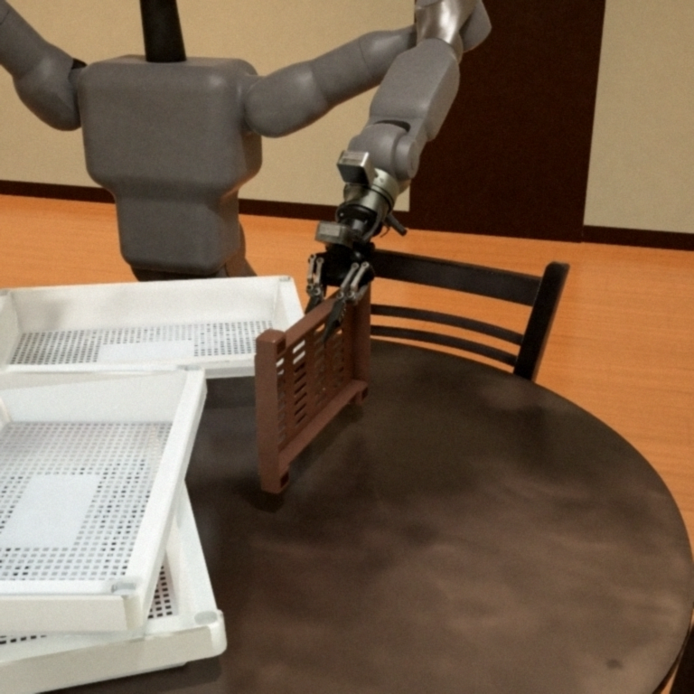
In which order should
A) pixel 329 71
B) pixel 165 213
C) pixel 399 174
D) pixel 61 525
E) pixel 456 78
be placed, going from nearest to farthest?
pixel 61 525 → pixel 399 174 → pixel 456 78 → pixel 329 71 → pixel 165 213

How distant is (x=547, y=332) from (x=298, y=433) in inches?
20.74

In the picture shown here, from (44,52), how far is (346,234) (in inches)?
31.93

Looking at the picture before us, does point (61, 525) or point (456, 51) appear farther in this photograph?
point (456, 51)

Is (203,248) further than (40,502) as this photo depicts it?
Yes

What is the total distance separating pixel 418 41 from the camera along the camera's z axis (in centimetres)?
153.1

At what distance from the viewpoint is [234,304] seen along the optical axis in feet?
5.580

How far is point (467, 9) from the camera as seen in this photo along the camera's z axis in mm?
1533

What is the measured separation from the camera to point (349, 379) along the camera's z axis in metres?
1.452

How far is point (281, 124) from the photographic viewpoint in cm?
167.1

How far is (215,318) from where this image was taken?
1700 millimetres

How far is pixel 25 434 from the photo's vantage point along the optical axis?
128.0 cm

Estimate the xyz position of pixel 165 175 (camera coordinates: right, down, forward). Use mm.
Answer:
(-325, -307, 1737)

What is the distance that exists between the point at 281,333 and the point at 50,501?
13.10 inches

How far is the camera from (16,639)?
3.326 feet

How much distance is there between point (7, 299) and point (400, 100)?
2.398 feet

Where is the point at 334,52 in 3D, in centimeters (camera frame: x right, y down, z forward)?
(-2.1, -49.9, 164.0)

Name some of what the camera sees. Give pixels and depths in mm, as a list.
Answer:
- dark wooden chair [545,286]: 1597 mm
- white perforated tray [267,295]: 1706 mm
- brown slotted panel [267,396]: 1165 mm
